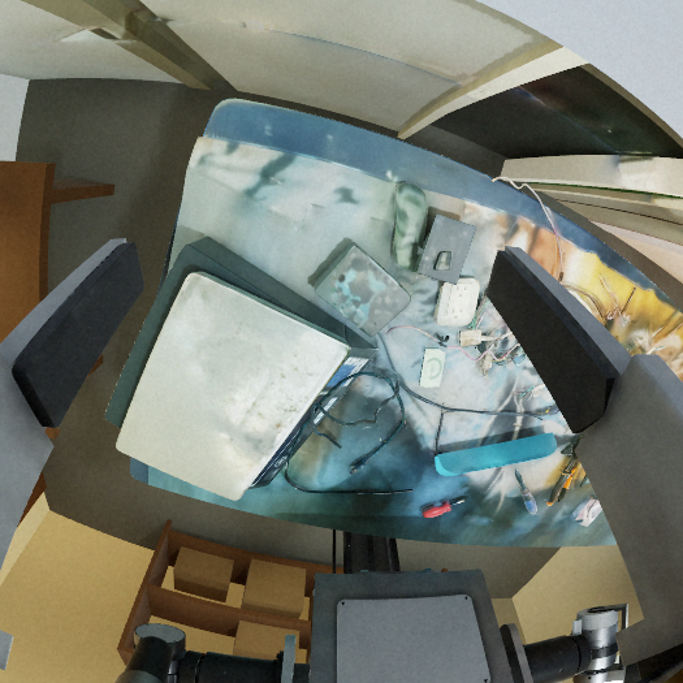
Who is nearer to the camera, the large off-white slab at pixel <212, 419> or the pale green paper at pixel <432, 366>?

large off-white slab

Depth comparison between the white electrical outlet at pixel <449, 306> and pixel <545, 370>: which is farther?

white electrical outlet at pixel <449, 306>

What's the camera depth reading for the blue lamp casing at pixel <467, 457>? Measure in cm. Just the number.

63.1

